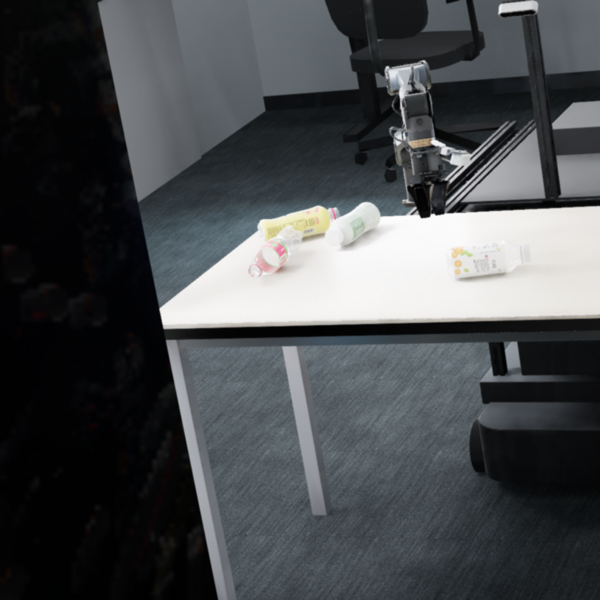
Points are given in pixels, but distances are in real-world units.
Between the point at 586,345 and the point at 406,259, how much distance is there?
2.441 feet

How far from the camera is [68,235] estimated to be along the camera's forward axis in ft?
12.192

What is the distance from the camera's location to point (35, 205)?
3.610 metres

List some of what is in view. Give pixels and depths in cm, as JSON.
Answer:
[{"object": "pale green bottle", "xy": [361, 217], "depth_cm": 445.5}]

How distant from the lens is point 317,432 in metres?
4.825

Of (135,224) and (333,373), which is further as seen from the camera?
(333,373)

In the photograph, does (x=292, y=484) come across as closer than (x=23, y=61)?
No

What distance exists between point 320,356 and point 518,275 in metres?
1.992

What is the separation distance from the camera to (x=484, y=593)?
14.232ft

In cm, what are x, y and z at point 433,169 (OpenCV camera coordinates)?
(27.9, -27.3, 406.3)

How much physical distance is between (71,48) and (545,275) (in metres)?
1.071

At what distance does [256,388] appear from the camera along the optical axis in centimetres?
579.9

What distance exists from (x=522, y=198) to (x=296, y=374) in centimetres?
69.7

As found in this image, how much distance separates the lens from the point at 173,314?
4.169m

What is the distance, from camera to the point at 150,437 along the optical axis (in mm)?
3994

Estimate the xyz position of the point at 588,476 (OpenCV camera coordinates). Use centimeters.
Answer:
(69.6, 42.6, 468.5)

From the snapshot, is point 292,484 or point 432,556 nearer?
point 432,556

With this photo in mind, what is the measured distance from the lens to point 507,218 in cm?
441.9
